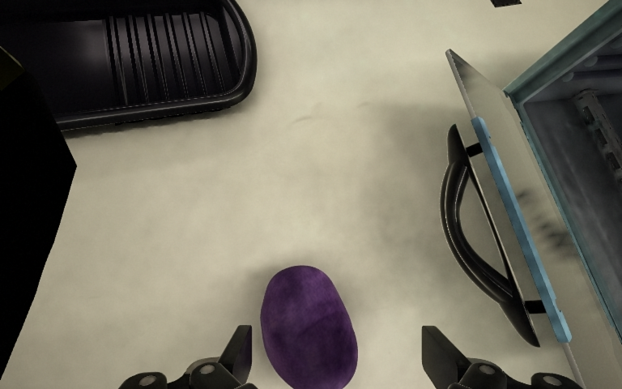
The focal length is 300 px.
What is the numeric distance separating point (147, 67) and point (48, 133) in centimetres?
33.0

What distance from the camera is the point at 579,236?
0.264 metres

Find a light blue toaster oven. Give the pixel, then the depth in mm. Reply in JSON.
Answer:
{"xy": [574, 91], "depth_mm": 307}

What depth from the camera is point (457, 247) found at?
0.186m

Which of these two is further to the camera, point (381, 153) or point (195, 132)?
point (381, 153)

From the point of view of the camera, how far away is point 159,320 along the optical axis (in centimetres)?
22.4

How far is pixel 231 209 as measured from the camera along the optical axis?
0.260 m

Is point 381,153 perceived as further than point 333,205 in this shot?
Yes

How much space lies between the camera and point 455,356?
0.120 metres

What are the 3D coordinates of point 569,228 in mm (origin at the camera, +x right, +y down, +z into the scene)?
(226, 29, 260)

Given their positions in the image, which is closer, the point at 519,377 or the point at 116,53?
the point at 519,377

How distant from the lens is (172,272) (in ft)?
0.775

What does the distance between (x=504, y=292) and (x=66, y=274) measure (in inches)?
11.80

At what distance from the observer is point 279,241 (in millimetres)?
259

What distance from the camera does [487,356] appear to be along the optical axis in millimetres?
258

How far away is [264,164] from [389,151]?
0.129 meters

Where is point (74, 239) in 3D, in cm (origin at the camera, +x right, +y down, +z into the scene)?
(-18.4, 3.5, 23.2)

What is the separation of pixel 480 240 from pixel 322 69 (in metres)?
0.240
